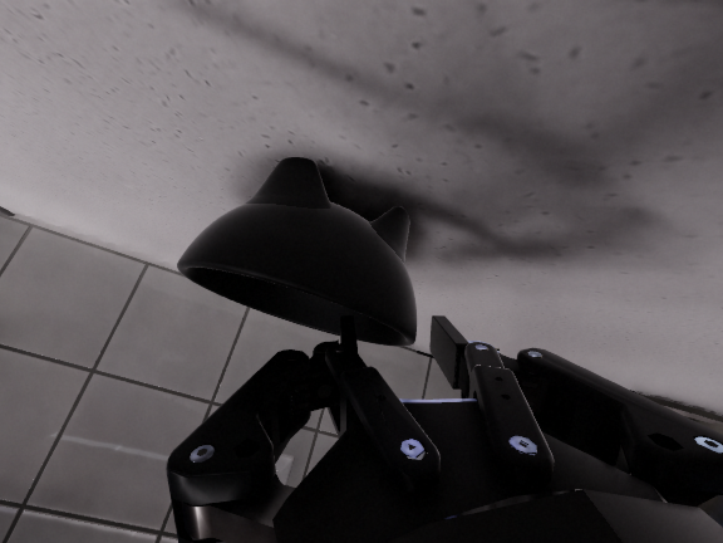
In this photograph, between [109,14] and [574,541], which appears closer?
[574,541]

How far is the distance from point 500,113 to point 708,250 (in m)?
0.109

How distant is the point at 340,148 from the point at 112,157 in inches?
6.51

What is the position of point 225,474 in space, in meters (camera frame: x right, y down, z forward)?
(-0.030, 0.045, 0.066)

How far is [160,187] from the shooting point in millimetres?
214

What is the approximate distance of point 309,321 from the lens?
214 mm

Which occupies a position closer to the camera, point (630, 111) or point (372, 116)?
point (630, 111)

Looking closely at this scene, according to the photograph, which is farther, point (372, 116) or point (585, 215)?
point (585, 215)

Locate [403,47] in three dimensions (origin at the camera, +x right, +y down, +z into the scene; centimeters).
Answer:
(1.1, -6.0, 8.3)

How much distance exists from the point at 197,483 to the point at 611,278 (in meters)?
0.201

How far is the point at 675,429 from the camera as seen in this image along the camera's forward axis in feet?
0.275

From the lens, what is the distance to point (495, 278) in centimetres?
20.9

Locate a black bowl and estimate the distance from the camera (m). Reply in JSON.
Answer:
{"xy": [304, 278], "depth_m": 0.104}

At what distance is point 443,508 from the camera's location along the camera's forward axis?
6.3 centimetres

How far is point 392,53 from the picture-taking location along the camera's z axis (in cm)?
8.5

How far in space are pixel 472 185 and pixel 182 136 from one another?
13.8 cm

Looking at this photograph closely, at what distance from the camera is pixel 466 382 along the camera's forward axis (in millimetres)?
129

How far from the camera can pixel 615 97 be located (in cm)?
8.3
